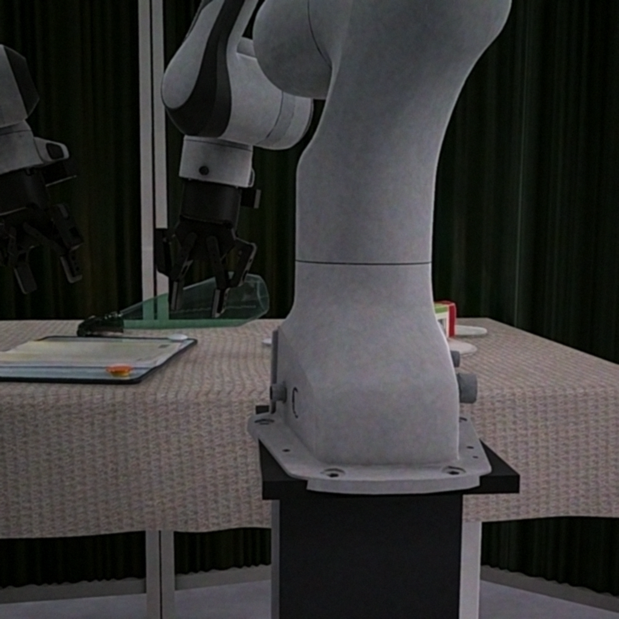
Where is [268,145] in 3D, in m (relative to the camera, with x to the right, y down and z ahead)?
(-0.048, -0.193, 0.877)

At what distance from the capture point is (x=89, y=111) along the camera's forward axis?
149.1cm

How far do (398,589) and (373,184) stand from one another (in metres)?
0.308

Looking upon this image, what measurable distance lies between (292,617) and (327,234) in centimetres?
29.1

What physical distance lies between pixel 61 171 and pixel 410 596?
753mm

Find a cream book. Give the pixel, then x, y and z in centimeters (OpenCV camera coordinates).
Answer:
(72, 349), at (-30.9, 5.2, 96.8)

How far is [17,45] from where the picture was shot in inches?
57.20

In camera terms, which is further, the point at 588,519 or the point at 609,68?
the point at 588,519

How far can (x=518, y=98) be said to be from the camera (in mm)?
1556

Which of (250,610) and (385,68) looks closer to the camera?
(385,68)

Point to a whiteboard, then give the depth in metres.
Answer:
[98,378], 0.805 metres

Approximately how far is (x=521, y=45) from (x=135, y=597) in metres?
1.532

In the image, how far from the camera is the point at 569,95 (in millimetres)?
1513

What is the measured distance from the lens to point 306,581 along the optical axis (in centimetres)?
56.1

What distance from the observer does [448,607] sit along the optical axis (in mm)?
575

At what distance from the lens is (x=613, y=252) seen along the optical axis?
1497mm

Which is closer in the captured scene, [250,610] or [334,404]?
[334,404]

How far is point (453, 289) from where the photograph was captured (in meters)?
1.665

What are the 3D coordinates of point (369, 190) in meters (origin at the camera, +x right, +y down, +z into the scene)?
(0.044, -0.088, 0.546)
